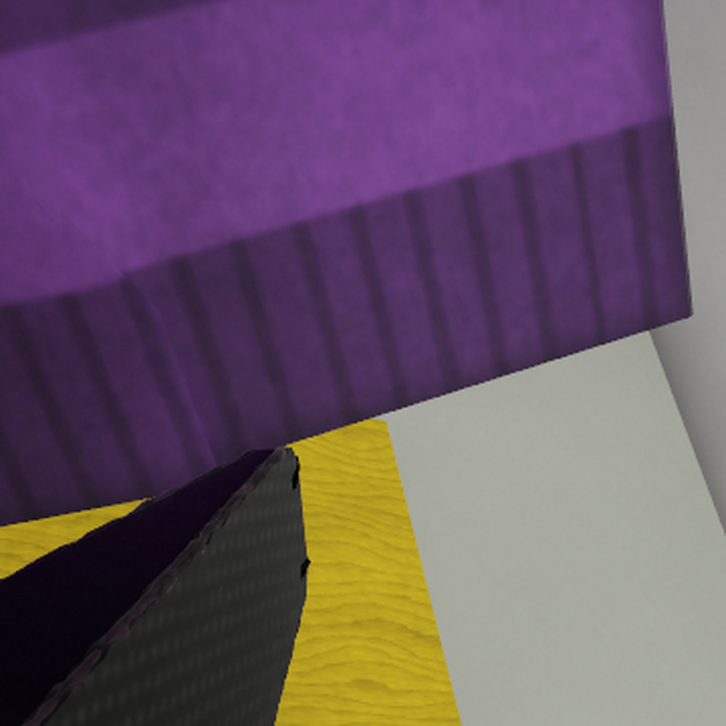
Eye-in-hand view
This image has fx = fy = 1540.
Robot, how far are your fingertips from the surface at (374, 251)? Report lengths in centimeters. 7.9 cm.
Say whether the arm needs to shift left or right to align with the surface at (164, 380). From what I can see, left.
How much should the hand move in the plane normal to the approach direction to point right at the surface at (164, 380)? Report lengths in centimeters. Move the gripper 4.8 cm left and 2.5 cm down.
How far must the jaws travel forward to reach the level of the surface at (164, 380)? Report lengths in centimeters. 6.7 cm along the approach axis.
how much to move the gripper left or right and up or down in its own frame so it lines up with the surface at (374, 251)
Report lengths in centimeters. The alignment correction needed for the surface at (374, 251) in the end effector's frame is 2.3 cm left and 1.1 cm down.
